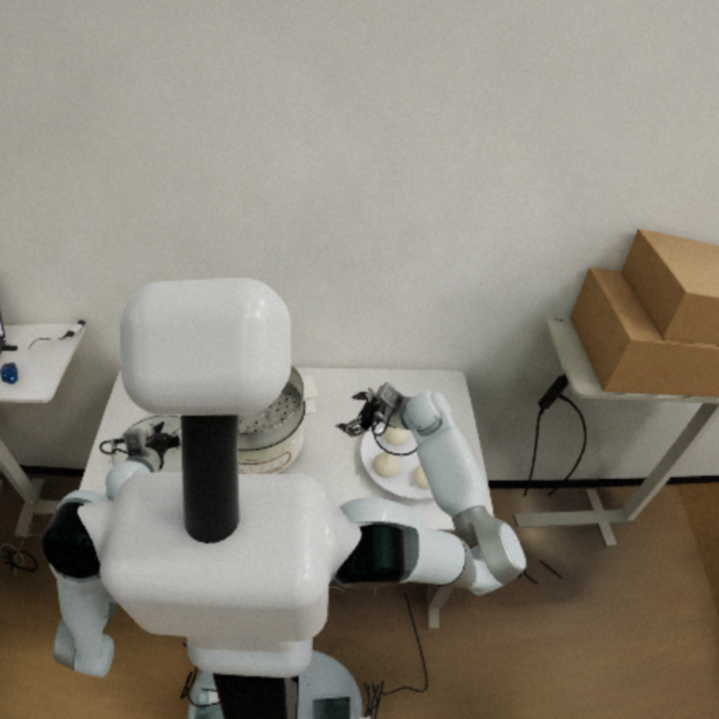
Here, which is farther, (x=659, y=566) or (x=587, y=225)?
(x=659, y=566)

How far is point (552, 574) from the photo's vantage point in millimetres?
1988

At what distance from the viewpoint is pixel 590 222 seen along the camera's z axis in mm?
1367

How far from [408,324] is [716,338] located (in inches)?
36.74

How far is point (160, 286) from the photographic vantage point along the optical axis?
0.419m

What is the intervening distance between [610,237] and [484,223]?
397 millimetres

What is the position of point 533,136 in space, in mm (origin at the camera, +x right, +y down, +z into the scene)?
(443, -566, 1199)

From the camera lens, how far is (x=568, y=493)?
7.512 ft

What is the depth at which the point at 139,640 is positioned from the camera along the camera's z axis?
1.661 m

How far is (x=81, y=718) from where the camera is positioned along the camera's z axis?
1396mm

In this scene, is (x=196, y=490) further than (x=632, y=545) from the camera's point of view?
No

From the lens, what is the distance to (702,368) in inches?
51.31

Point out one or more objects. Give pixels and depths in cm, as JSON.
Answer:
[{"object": "carton", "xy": [621, 364], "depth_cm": 128.9}]

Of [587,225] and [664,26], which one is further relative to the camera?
[587,225]

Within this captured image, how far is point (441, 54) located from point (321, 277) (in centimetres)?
70.5

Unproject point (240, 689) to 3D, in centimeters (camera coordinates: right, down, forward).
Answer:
(-23.1, 66.6, 89.0)

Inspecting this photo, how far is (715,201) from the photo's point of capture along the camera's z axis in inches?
50.74

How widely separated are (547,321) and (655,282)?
0.384 meters
